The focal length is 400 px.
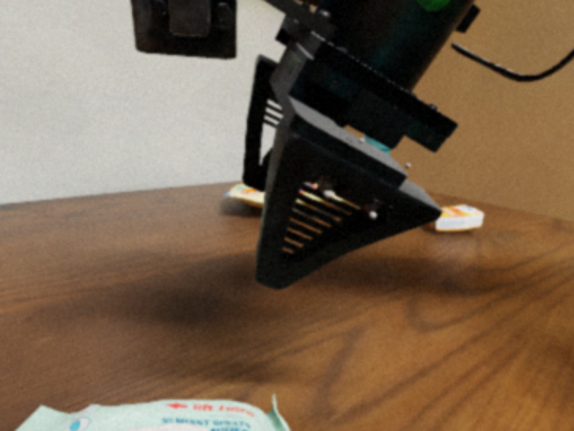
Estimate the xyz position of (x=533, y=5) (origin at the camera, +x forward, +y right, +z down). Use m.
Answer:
(0.727, 0.440, -0.372)

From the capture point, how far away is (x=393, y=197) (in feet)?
0.478

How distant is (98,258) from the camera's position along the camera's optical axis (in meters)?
0.416

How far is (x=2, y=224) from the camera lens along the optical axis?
50.0 centimetres

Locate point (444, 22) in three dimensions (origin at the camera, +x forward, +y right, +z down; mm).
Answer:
(163, 63, -76)

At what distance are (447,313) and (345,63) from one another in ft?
0.915

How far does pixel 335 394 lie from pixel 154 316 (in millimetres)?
153

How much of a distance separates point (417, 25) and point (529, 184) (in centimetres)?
73.6

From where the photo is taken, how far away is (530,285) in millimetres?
424

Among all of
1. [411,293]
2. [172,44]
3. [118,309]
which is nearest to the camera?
[172,44]

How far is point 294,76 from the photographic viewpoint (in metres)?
0.146

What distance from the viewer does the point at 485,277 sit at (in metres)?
0.437

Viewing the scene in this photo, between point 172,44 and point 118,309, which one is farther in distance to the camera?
point 118,309

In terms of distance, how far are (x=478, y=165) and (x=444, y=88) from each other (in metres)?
0.179

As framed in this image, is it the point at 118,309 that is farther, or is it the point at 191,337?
the point at 118,309

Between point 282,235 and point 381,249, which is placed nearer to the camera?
point 282,235

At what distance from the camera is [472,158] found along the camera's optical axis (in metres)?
0.838

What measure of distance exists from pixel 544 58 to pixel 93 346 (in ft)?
2.722

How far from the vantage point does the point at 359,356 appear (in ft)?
0.918

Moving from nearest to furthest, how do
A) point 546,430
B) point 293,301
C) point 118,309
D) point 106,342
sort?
1. point 546,430
2. point 106,342
3. point 118,309
4. point 293,301

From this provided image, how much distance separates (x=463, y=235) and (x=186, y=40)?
20.91 inches

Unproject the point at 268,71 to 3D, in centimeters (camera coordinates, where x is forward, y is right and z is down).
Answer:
(23.5, -1.1, -8.2)

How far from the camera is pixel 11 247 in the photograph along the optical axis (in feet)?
1.407
